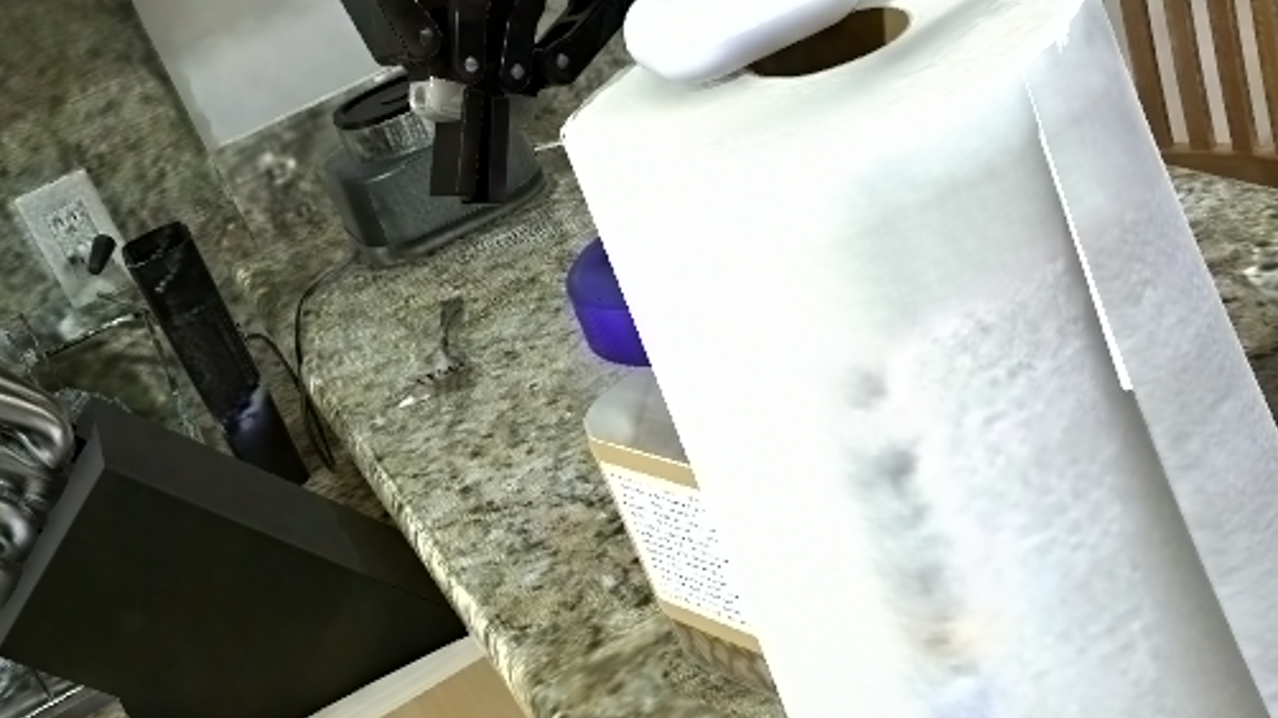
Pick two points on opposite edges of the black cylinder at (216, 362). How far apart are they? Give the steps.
True size ≈ 4.9 cm
Edges: (188, 377), (246, 347)
Size in the image = √((246 − 188)² + (377 − 347)²) = 65 px
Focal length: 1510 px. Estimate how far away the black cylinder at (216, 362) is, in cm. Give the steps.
Distance from the camera = focal length × true size / size in the image = 1510 × 4.9 / 65 = 113.8 cm
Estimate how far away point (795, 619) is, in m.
0.390
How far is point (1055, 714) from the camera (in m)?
0.374
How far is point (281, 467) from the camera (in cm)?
119.7
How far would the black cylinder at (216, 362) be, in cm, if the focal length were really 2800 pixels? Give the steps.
Distance from the camera = focal length × true size / size in the image = 2800 × 4.9 / 65 = 211.1 cm
